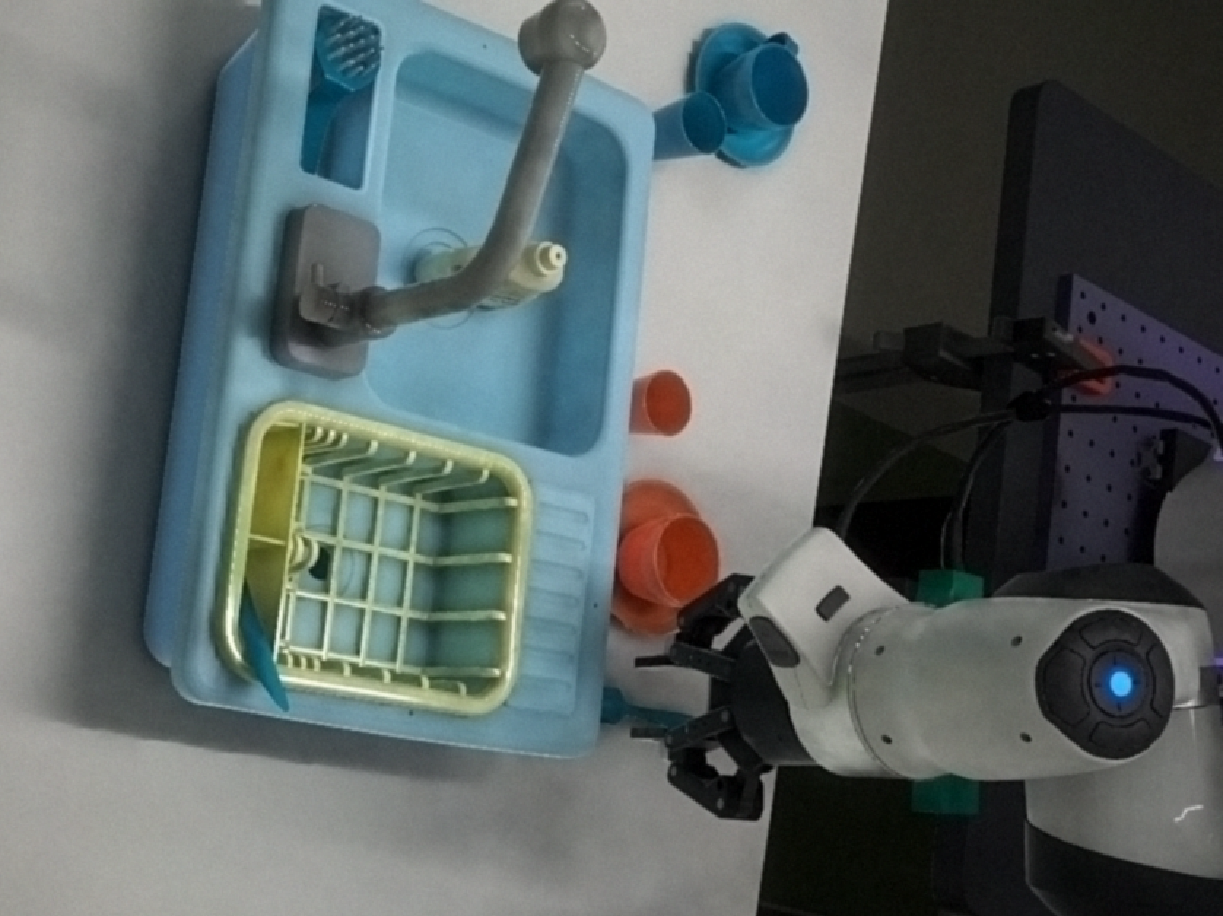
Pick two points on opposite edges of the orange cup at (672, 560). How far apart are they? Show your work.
Physical size ≈ 6.5 cm
Opposite edges: (624, 585), (716, 539)
Size in pixels = √((716 - 624)² + (585 - 539)²) = 103 px
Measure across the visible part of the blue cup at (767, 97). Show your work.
Physical size ≈ 5.6 cm
Opposite edges: (746, 52), (783, 129)
Size in pixels = √((783 - 746)² + (129 - 52)²) = 85 px
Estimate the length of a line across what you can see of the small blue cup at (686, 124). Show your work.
Physical size ≈ 3.9 cm
Opposite edges: (682, 96), (691, 157)
Size in pixels = √((691 - 682)² + (157 - 96)²) = 62 px
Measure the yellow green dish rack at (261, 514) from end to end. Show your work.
Physical size ≈ 14.1 cm
Opposite edges: (355, 698), (397, 427)
Size in pixels = √((397 - 355)² + (698 - 427)²) = 274 px
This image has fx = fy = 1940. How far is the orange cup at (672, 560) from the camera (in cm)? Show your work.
Distance from the camera = focal length × physical size / size in pixels = 1940 × 6.5 / 103 = 122.4 cm
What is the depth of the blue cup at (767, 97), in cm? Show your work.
Distance from the camera = focal length × physical size / size in pixels = 1940 × 5.6 / 85 = 127.8 cm
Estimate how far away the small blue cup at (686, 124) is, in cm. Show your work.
Distance from the camera = focal length × physical size / size in pixels = 1940 × 3.9 / 62 = 122.0 cm
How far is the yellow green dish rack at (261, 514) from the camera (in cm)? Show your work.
Distance from the camera = focal length × physical size / size in pixels = 1940 × 14.1 / 274 = 99.8 cm
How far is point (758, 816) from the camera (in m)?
1.07
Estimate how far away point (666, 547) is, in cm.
124.6
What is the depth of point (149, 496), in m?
1.02
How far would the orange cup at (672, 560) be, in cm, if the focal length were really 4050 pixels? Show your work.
Distance from the camera = focal length × physical size / size in pixels = 4050 × 6.5 / 103 = 255.6 cm
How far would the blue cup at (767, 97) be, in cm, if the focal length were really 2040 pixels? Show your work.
Distance from the camera = focal length × physical size / size in pixels = 2040 × 5.6 / 85 = 134.4 cm
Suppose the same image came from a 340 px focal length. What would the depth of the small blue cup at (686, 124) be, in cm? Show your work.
Distance from the camera = focal length × physical size / size in pixels = 340 × 3.9 / 62 = 21.4 cm
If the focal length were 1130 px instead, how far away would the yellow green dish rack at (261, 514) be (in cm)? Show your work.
Distance from the camera = focal length × physical size / size in pixels = 1130 × 14.1 / 274 = 58.1 cm
